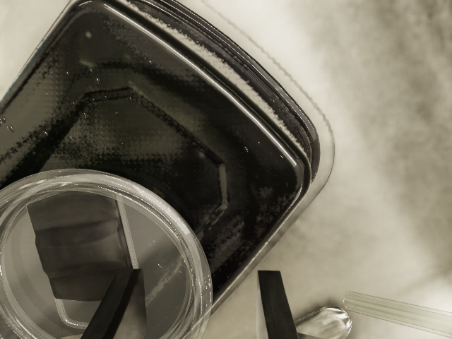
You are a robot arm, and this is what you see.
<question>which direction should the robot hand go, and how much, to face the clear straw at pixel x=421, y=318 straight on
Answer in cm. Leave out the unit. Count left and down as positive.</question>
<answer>-9.6, 3.7</answer>
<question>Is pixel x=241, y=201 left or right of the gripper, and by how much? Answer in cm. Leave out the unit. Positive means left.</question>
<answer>-1.4</answer>
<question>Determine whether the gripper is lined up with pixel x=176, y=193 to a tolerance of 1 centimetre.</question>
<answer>no</answer>
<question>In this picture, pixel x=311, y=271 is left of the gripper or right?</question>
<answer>right</answer>
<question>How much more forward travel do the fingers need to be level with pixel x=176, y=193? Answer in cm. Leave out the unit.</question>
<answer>2.9</answer>
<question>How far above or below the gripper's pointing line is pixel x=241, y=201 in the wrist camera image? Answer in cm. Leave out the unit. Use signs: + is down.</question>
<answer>-2.2</answer>
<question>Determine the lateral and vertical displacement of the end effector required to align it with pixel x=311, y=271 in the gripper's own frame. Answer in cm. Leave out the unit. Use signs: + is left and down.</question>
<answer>-5.5, 3.8</answer>
